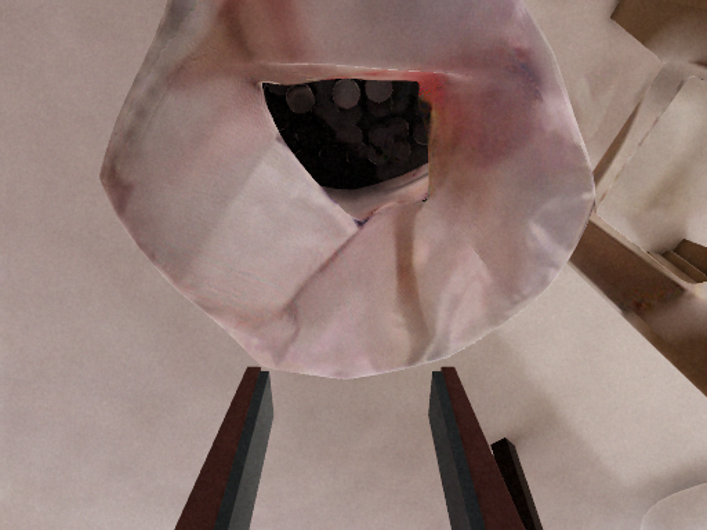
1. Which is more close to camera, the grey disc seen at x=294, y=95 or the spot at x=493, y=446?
The grey disc seen at x=294, y=95.
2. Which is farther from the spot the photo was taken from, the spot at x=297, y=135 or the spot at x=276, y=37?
The spot at x=297, y=135.
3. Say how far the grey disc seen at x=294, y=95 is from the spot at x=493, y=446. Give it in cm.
About 96.7 cm.
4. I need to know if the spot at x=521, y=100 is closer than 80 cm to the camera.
Yes.
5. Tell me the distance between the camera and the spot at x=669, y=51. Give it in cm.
About 50.6 cm.
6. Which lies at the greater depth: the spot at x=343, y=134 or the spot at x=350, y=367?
The spot at x=343, y=134.
